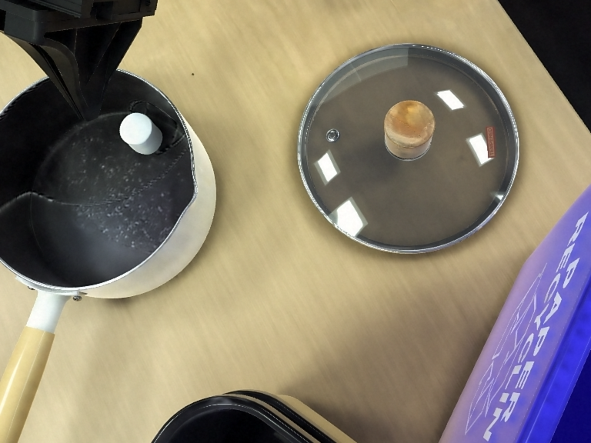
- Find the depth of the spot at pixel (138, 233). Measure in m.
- 0.523 m
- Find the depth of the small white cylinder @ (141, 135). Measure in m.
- 0.510 m
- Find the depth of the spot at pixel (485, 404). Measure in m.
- 0.324 m
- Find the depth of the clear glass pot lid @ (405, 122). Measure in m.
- 0.460 m
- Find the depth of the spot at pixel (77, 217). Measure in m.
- 0.532 m
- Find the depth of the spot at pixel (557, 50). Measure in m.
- 1.292 m
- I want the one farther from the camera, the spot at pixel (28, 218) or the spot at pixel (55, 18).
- the spot at pixel (28, 218)
